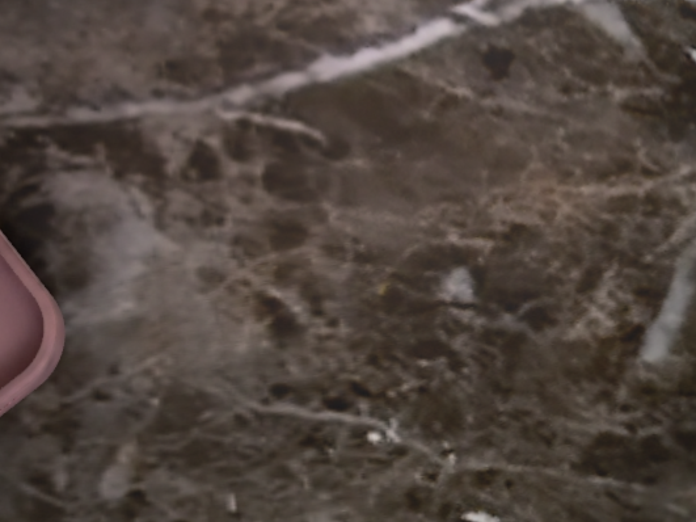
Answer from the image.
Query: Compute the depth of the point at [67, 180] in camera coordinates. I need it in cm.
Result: 22.0cm or so.
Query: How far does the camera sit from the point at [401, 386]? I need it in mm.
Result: Somewhere near 212mm.
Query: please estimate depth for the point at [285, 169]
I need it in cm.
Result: Roughly 22.3cm.
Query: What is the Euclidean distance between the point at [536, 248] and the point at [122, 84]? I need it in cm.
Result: That's roughly 10.3cm.
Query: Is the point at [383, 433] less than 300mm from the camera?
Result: yes
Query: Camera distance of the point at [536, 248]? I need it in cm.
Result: 22.1cm.
